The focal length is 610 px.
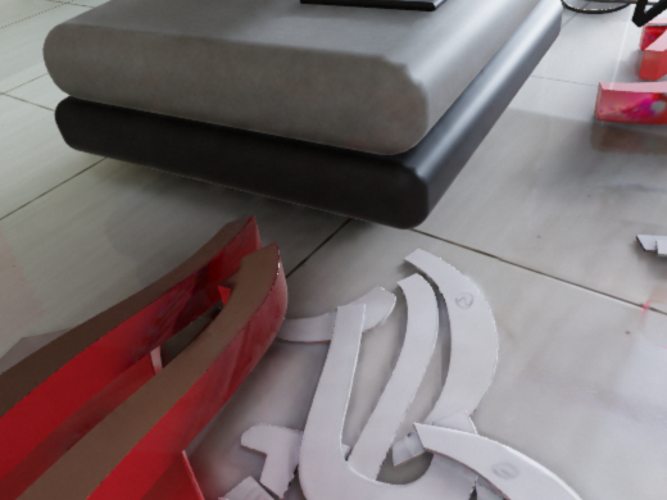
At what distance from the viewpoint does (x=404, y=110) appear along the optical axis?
49.3cm

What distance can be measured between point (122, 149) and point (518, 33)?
48.0 centimetres

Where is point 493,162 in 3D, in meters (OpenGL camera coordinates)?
(0.190, 0.104, -0.726)

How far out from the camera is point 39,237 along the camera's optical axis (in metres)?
0.721

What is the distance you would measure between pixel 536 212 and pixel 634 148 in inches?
6.82

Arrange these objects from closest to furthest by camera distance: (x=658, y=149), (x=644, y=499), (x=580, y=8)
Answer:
(x=644, y=499) < (x=658, y=149) < (x=580, y=8)

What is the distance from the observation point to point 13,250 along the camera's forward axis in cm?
70.7

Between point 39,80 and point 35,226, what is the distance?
1.699 ft

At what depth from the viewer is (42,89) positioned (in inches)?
43.09

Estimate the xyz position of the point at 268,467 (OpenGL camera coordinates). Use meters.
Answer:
(-0.047, -0.158, -0.443)

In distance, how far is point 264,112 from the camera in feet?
1.817

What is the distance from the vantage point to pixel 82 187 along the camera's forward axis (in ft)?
2.627

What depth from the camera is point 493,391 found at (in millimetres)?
474

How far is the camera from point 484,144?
2.494 ft

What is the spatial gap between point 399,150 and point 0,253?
0.487 meters

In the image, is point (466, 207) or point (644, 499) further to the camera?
point (466, 207)

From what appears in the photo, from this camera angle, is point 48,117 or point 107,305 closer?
point 107,305
